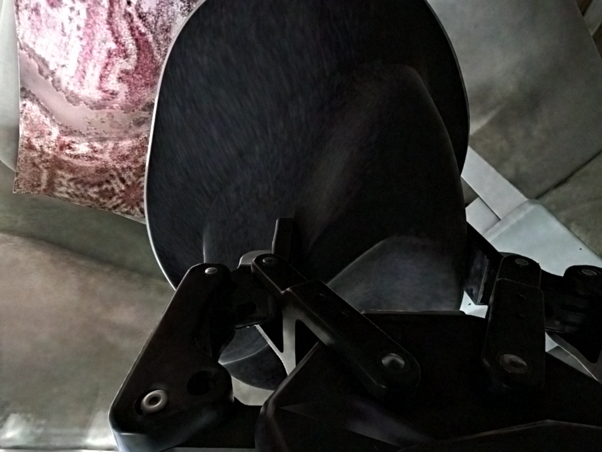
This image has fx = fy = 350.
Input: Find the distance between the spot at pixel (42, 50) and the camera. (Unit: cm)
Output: 32.0 cm or so.
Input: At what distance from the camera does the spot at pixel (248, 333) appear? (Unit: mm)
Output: Close to 173 mm.
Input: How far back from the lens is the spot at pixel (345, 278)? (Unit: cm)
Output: The depth is 15.5 cm.
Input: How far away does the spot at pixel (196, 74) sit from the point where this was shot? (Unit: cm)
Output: It's roughly 18.3 cm from the lens.
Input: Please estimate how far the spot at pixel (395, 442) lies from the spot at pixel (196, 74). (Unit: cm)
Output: Just about 18.2 cm.
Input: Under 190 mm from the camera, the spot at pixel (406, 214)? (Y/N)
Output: Y.
